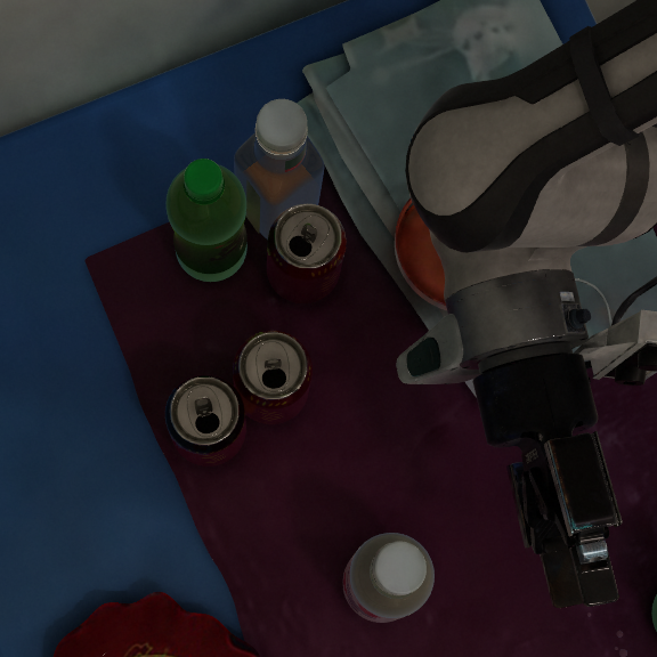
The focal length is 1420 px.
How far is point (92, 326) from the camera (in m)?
1.263
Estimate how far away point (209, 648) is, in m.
1.191
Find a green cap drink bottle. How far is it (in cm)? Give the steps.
Pixel: (218, 236)
Opposite edges: (172, 229), (245, 219)
Size in the image = sqrt((245 - 172)**2 + (229 - 219)**2) = 74 px
Actual size ~ 5.9 cm
Distance from the camera = focal length * actual size / size in the image = 1420 * 5.9 / 74 = 113.2 cm
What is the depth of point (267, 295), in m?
1.265
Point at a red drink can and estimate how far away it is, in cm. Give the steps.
Pixel: (269, 361)
Opposite edges: (232, 377), (312, 377)
Size in the image = 312 - 232 = 80 px
Actual size ~ 6.4 cm
Distance from the camera = focal length * actual size / size in the image = 1420 * 6.4 / 80 = 113.6 cm
